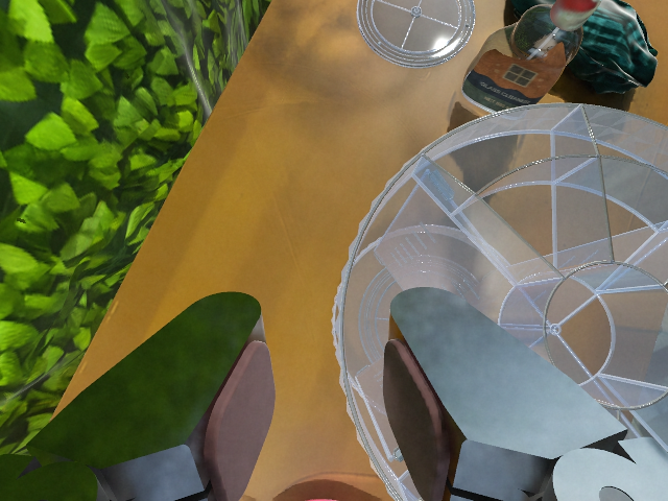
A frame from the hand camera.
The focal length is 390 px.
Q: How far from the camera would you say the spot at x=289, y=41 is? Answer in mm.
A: 541 mm
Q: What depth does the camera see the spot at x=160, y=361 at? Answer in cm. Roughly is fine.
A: 9 cm
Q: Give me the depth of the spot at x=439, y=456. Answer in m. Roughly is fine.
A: 0.07 m
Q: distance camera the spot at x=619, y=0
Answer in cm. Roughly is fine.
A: 53 cm
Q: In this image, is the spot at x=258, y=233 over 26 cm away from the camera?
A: yep
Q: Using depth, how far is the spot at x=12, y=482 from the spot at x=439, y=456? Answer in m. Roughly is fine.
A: 0.07 m
